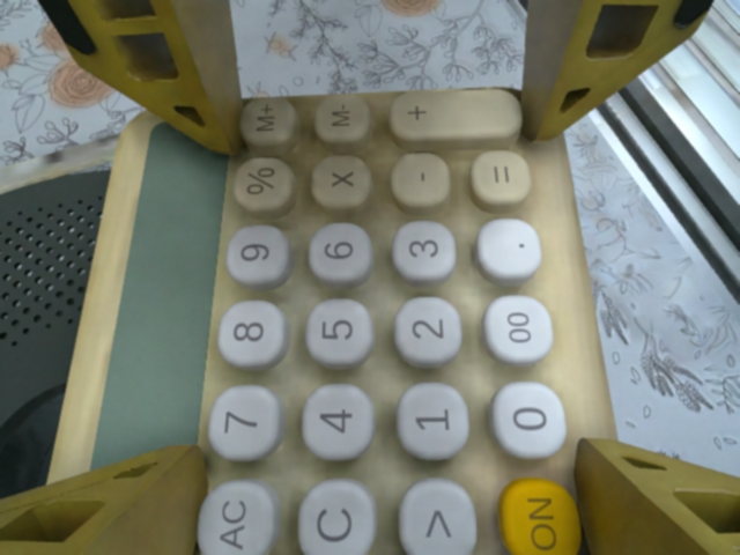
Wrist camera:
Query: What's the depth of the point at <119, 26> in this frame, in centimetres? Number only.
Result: 9.0
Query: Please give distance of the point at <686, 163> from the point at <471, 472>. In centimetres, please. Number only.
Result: 24.9
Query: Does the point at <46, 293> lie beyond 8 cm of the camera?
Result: yes
